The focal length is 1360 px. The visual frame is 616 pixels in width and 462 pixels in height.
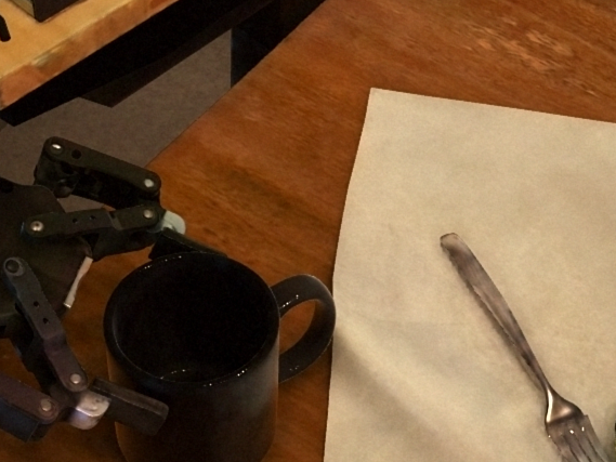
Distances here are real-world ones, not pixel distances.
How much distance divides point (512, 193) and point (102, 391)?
0.317m

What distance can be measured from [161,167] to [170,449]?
0.742ft

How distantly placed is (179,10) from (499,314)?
311 millimetres

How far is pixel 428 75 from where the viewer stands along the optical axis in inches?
35.37

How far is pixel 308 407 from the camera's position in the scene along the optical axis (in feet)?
2.403

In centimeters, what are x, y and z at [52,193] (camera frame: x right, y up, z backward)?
(-12.2, 1.8, -67.3)

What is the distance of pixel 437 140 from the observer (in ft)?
2.817

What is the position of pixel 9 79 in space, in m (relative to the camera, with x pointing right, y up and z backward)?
(-0.174, 0.088, -0.829)

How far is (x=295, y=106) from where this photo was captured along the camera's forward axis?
875 millimetres

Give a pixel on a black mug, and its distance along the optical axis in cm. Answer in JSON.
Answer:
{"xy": [221, 346], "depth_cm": 72.8}

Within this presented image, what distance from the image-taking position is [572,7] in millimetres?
948

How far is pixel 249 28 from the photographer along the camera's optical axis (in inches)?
43.06

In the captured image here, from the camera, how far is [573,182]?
0.840 m

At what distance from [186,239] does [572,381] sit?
22.9 cm

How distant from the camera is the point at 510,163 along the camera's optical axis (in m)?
0.849

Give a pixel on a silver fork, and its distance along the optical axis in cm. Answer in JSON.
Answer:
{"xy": [572, 418], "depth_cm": 72.7}
